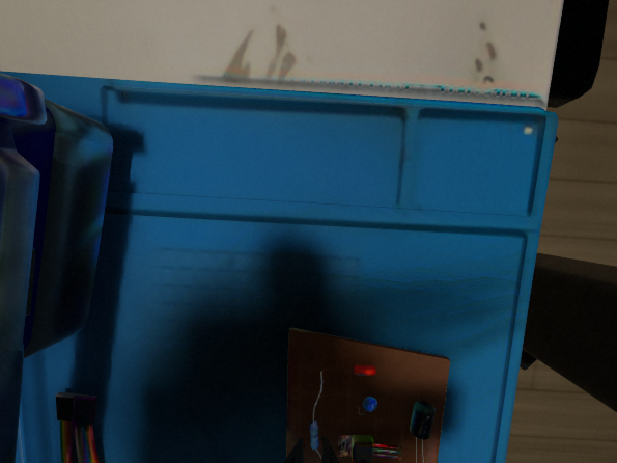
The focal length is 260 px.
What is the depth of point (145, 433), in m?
0.123
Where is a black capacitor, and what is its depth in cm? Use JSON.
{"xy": [425, 413], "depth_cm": 11.0}
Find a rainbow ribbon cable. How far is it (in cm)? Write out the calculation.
Pixel: (72, 411)
Edges: (60, 445), (95, 443)
Size in pixels = √((95 - 60)² + (445 - 443)²) = 35 px
True size ≈ 1.7 cm
Distance = focal length × true size / size in pixels = 260 × 1.7 / 35 = 12.6 cm
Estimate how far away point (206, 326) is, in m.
0.117
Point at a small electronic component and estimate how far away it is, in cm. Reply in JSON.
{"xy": [349, 446], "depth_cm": 11.8}
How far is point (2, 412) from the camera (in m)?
0.073
